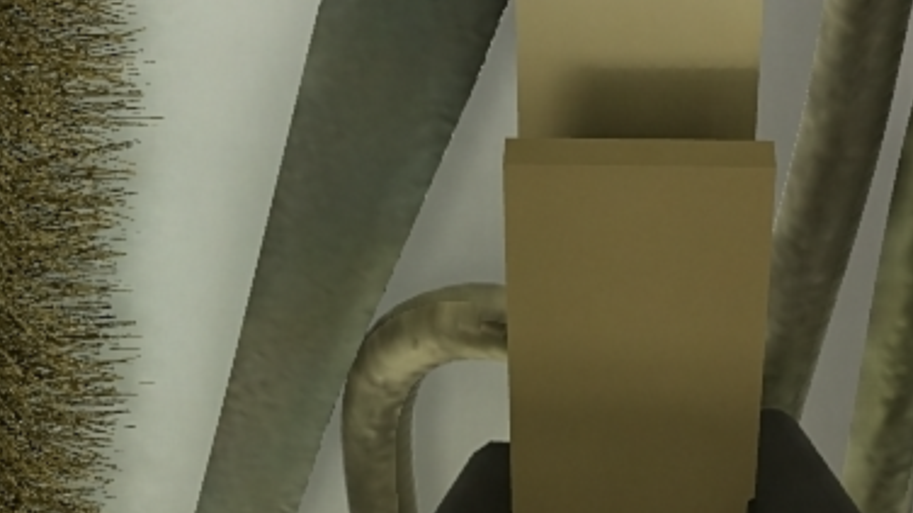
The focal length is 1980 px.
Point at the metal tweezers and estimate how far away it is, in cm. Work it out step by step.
Pixel: (346, 159)
Opposite edges: (301, 82), (448, 141)
Size in the image = √((448 - 301)² + (141 - 82)²) = 158 px
Physical size ≈ 1.0 cm
Depth = focal length · physical size / size in the image = 1980 · 1.0 / 158 = 12.5 cm
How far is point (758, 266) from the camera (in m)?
0.087
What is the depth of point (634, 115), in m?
0.096
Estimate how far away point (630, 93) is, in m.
0.095
